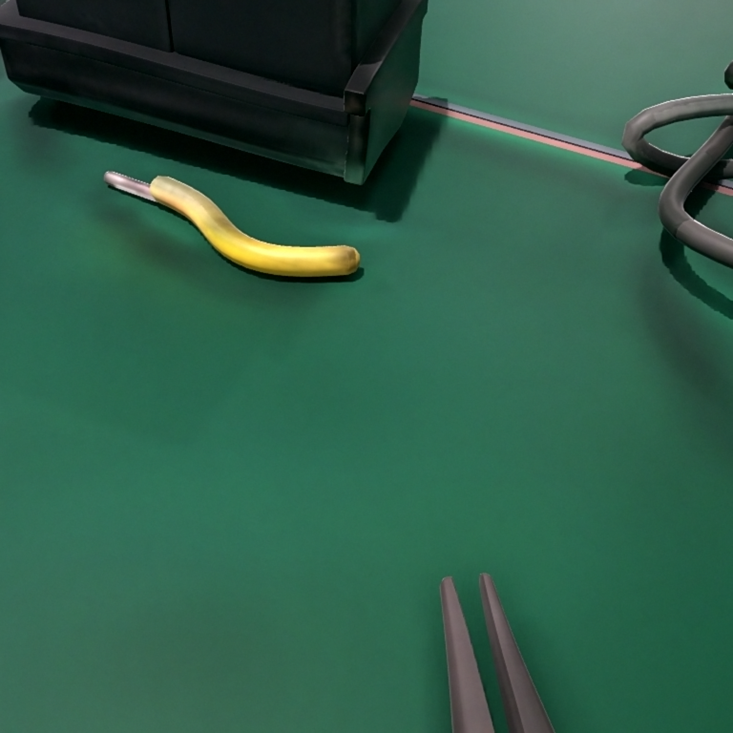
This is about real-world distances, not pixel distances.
The spot at (x=4, y=500) and the spot at (x=96, y=15) sit about eleven centimetres from each other.
The segment joining the cable at (x=680, y=182) and the spot at (x=344, y=302) has a length of eight centimetres.
Seen from the camera, the cable at (x=680, y=182) lies at a depth of twenty centimetres.
The distance from the camera to the spot at (x=688, y=317) comes out to nineteen centimetres.
A string stretched from the spot at (x=217, y=635) to the spot at (x=205, y=400) would measure five centimetres.
